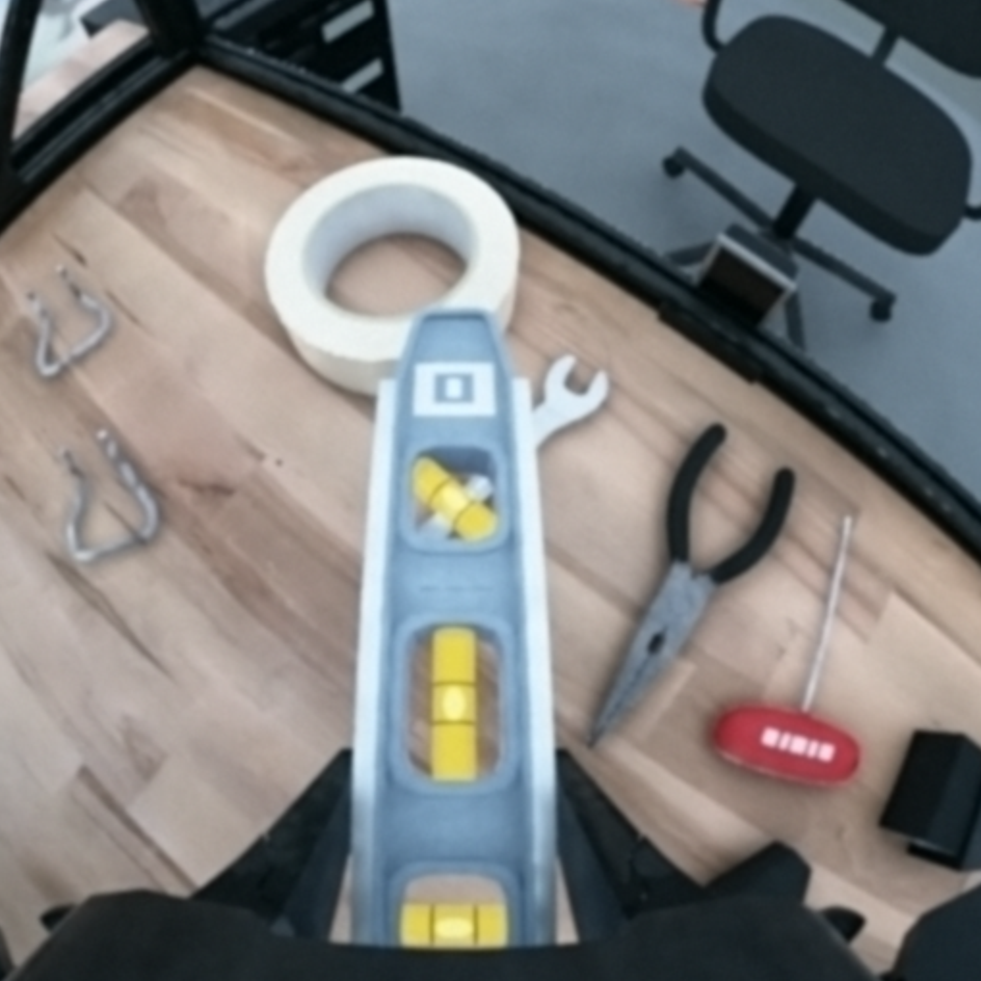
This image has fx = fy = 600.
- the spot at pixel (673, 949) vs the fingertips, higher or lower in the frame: lower
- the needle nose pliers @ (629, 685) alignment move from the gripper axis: 2.8 in to the right, then 2.0 in down
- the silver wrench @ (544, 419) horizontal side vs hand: right
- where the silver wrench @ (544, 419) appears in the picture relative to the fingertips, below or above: above
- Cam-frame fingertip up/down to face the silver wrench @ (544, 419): up
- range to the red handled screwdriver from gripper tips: 7.2 in
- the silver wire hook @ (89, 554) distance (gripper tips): 8.6 in
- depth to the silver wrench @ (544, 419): 10.4 in
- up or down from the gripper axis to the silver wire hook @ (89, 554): down
